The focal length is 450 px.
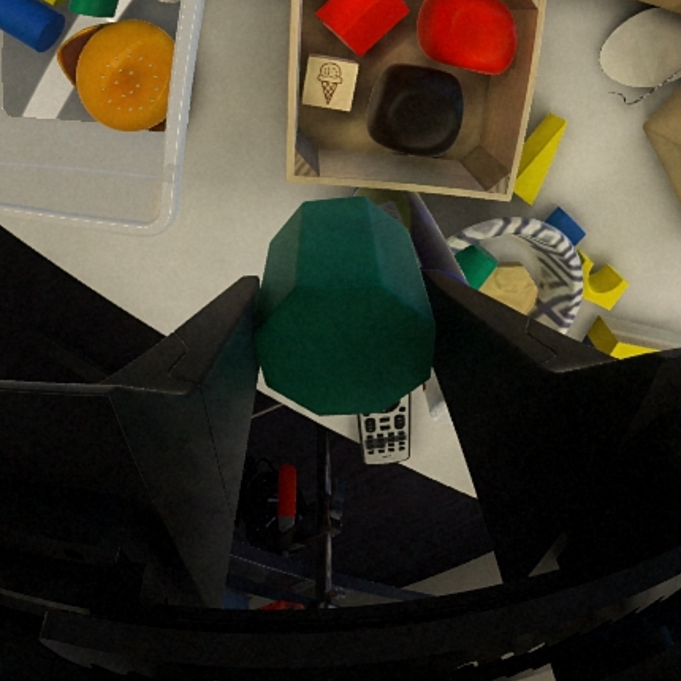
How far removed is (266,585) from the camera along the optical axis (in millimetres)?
383

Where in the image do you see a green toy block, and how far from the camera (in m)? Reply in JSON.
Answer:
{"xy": [349, 336], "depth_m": 0.090}

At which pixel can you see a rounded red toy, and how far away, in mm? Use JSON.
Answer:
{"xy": [448, 40], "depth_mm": 194}

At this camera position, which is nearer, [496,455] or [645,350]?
[496,455]

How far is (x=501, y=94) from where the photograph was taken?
0.232 metres

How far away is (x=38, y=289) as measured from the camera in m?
1.187

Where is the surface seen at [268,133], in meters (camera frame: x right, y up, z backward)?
(-0.046, 0.133, -0.267)

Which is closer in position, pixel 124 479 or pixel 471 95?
pixel 124 479

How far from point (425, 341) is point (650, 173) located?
0.339m

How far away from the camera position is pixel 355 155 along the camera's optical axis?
0.267 m

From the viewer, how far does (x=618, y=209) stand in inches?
12.36

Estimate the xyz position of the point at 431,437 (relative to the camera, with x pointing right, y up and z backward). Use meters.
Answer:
(0.099, -0.107, -0.480)

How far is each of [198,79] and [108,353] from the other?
4.379 feet

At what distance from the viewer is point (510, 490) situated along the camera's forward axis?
0.074 meters

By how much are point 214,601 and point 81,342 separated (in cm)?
151.7

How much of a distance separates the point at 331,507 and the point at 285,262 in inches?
14.23

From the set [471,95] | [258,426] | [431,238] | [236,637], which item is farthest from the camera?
[258,426]

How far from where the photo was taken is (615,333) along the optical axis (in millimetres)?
363

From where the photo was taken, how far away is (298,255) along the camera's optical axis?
91mm
